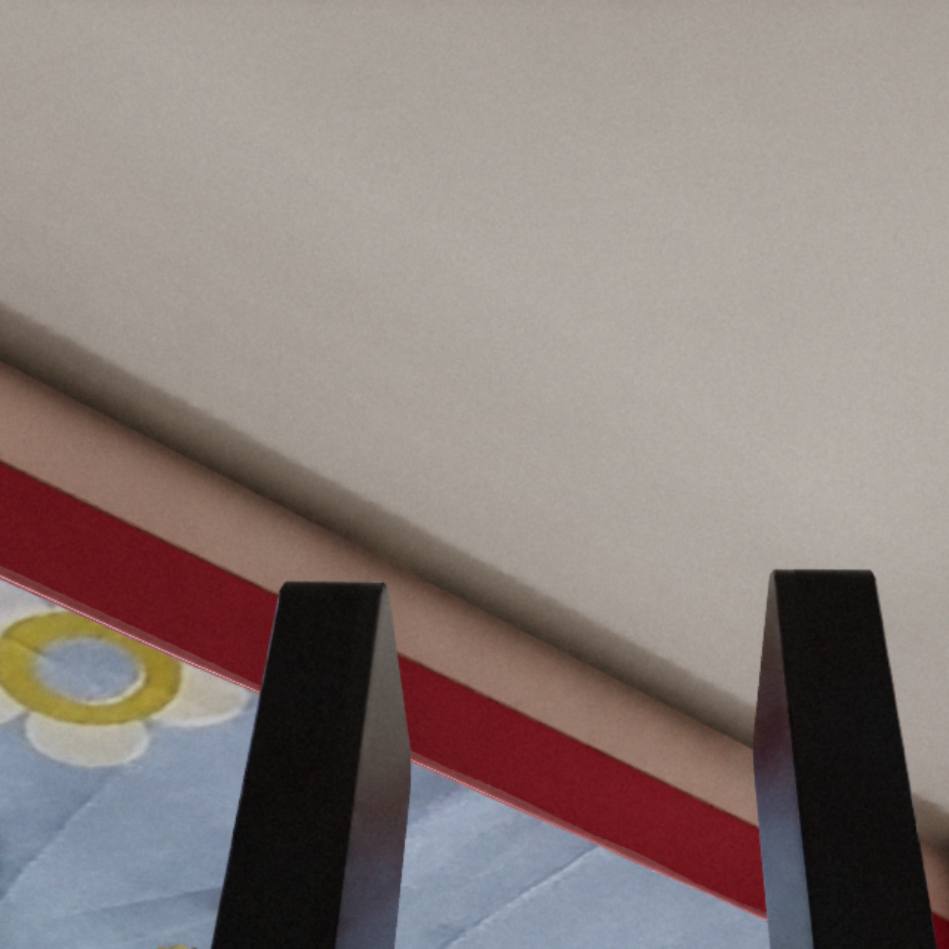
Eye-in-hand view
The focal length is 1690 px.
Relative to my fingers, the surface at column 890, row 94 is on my right.
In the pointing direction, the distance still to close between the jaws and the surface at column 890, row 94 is 7.5 centimeters.
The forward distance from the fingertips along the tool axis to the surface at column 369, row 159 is 7.3 centimeters.
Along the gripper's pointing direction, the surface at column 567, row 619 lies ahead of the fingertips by 7.9 centimeters.
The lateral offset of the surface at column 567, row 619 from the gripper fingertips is 0.2 centimeters to the left.
